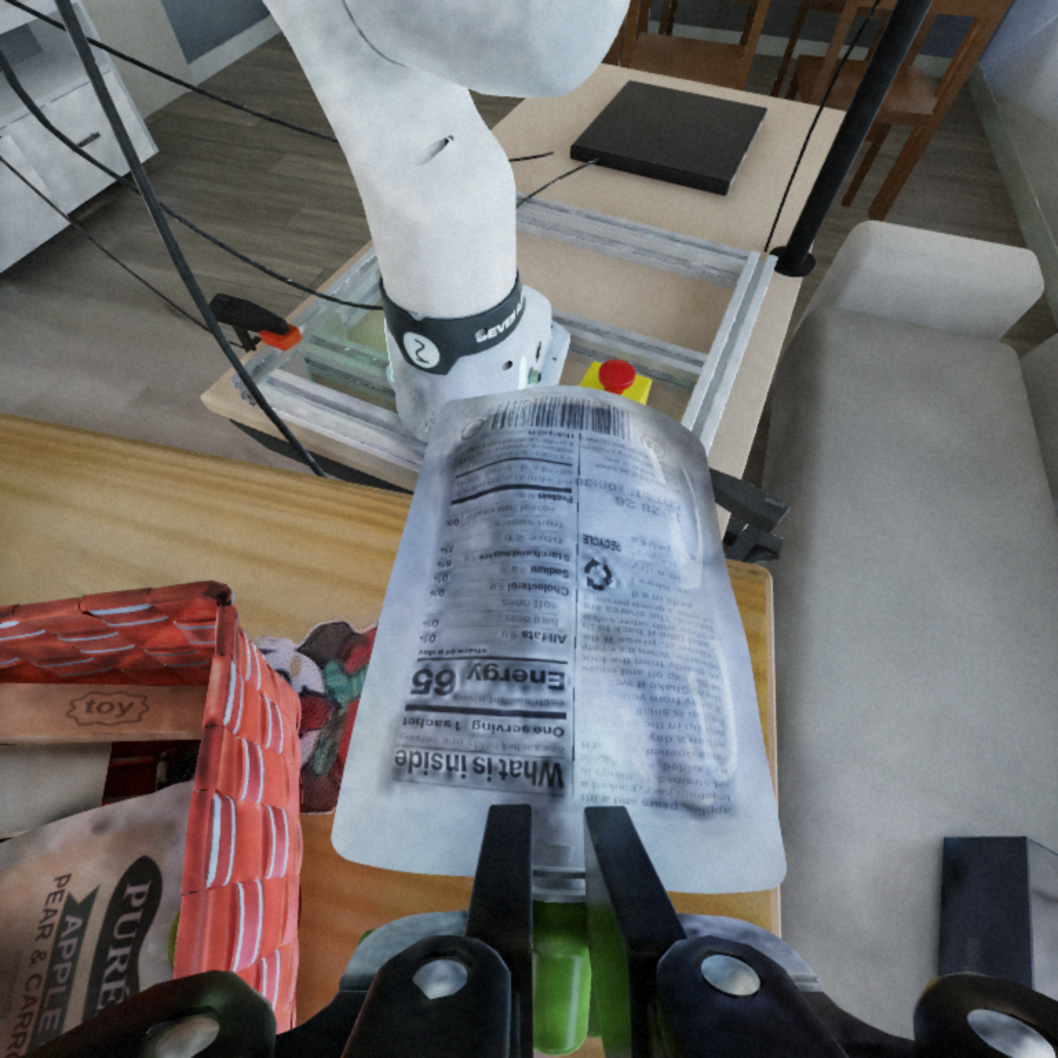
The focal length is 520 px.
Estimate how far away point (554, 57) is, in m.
0.240
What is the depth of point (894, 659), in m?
0.820
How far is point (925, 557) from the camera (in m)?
0.906
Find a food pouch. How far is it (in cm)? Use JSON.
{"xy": [620, 692], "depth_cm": 9.7}
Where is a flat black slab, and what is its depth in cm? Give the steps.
Location: (634, 134)
Edges: (596, 116), (747, 152)
Size in the image = √((747 − 596)² + (152 − 116)²) = 155 px
True size ≈ 28.0 cm
Depth = focal length × true size ÷ size in the image = 520 × 28.0 ÷ 155 = 93.9 cm
